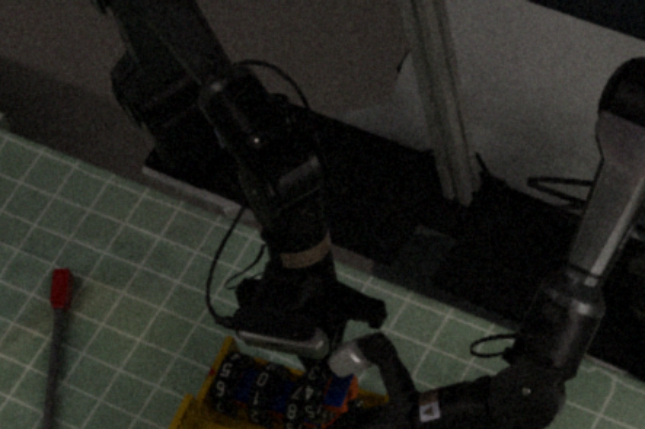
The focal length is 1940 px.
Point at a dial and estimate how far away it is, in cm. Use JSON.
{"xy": [259, 409], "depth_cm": 191.7}
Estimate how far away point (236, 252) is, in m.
2.082
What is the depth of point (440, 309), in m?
1.992
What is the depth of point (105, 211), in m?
2.146
